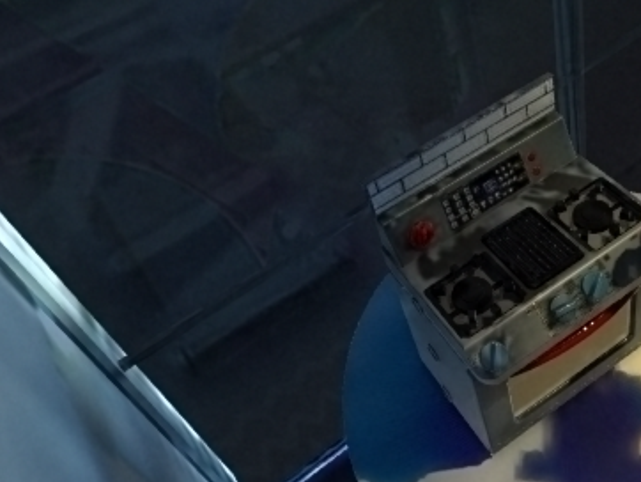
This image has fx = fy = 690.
Query: Let me know the depth of the grey toy oven near <530, 217>. [metres]
Result: 1.058 m.
Query: Could you estimate how far the spot at pixel <415, 181> is from the camera, in metres?
Result: 1.044 m.
Query: please estimate depth for the spot at pixel <50, 452>
[metres]
Result: 1.002 m.
